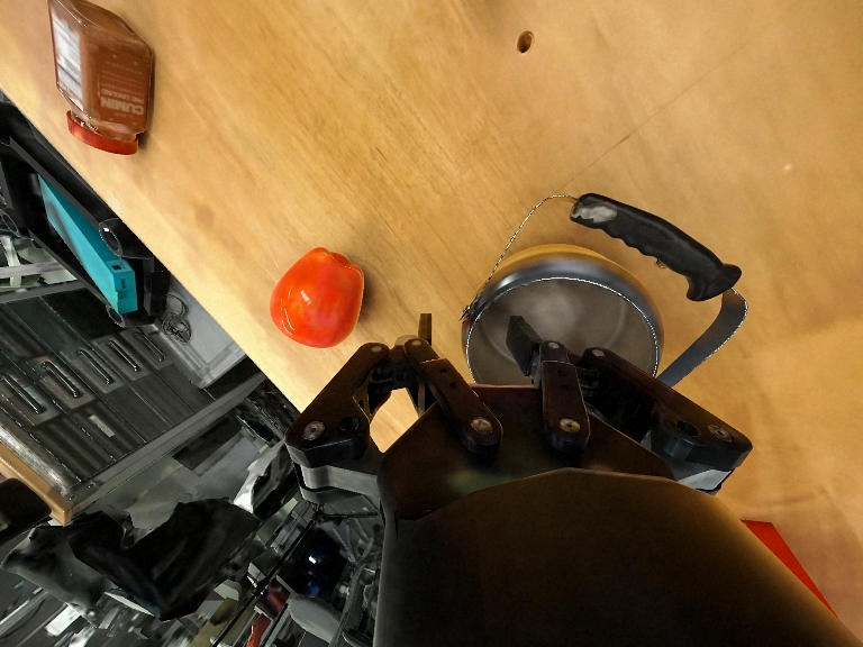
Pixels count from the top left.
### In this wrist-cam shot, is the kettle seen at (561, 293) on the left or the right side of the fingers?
right

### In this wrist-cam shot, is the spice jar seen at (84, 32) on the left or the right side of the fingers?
left

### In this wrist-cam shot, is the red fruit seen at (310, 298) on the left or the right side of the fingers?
left

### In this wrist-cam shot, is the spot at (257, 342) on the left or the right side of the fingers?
left

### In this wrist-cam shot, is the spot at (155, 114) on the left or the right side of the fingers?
left

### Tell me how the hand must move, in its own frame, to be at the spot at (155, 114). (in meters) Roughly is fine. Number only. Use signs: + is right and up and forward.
-0.30, 0.15, 0.18

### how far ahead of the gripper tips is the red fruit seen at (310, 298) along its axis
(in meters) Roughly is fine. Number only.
0.04

